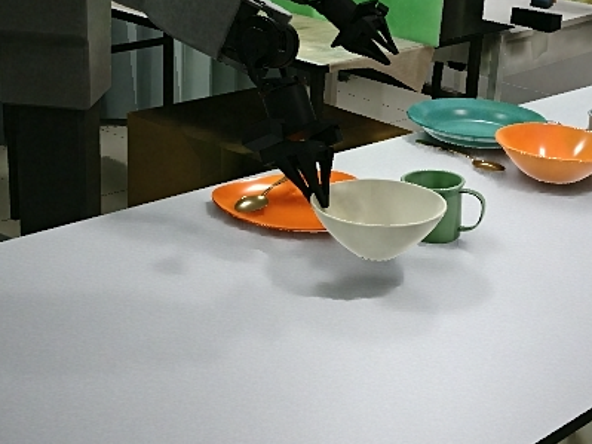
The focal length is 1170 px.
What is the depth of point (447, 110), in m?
2.149
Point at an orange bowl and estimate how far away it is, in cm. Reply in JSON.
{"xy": [561, 165], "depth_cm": 179.7}
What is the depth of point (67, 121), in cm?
204.5
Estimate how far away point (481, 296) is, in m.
1.440
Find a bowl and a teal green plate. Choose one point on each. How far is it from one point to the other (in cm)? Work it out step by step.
Bowl: at (389, 229), depth: about 137.6 cm
Teal green plate: at (454, 118), depth: about 214.8 cm
Difference across the image: about 23.8 cm
Depth difference = 214.8 - 137.6 = 77.2 cm
Straight-line distance = sqrt(difference across the image^2 + depth difference^2) = sqrt(23.8^2 + 77.2^2) = 80.8 cm
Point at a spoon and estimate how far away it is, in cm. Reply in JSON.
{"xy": [242, 205], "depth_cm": 165.6}
